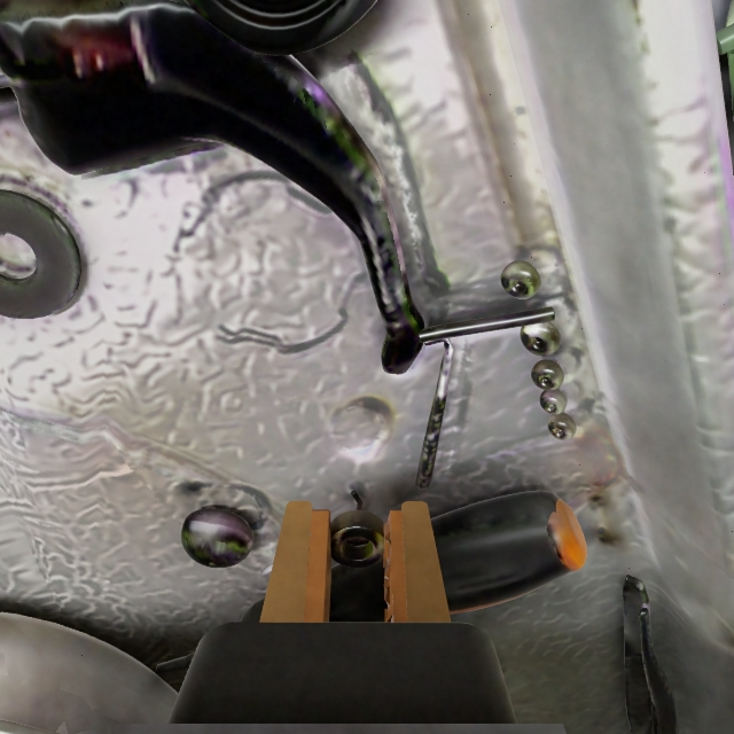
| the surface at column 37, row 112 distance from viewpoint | 117 millimetres |
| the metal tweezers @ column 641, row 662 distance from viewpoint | 201 millimetres |
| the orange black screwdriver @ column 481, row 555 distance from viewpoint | 159 millimetres |
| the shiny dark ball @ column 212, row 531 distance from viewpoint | 168 millimetres |
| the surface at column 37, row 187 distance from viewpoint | 133 millimetres |
